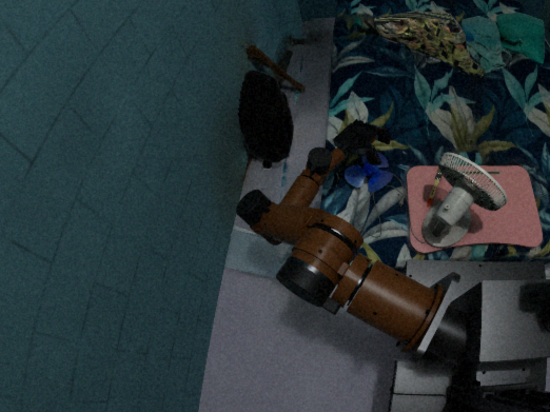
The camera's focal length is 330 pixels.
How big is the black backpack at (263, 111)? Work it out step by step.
Actual size ≈ 51.7 cm
Endpoints: (255, 70), (274, 162)
Apparent size = √((274 - 255)² + (162 - 70)²) = 94 px
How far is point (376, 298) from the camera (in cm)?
59.4
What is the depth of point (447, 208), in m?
0.964
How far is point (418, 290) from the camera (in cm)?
60.4
